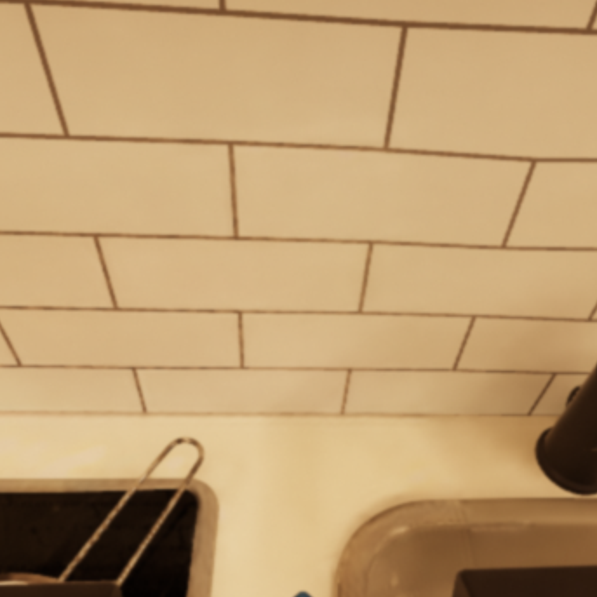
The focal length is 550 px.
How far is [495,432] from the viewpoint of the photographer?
26.9 centimetres

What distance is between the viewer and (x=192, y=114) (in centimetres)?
16.5

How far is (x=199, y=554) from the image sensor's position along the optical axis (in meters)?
0.217

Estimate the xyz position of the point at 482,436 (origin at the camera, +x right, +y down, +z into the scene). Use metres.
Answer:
(0.092, 0.069, 0.267)

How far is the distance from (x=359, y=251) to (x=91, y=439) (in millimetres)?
156

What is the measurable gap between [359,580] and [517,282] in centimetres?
13.2

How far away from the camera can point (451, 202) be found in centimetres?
18.7

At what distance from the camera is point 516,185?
0.598 feet

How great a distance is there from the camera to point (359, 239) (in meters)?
0.197

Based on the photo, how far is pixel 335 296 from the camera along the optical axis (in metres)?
0.217

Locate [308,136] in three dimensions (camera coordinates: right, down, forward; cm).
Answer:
(0.3, -4.8, 17.0)

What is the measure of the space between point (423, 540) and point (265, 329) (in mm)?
116

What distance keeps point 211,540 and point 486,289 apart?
0.493 feet

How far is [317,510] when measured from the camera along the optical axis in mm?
236
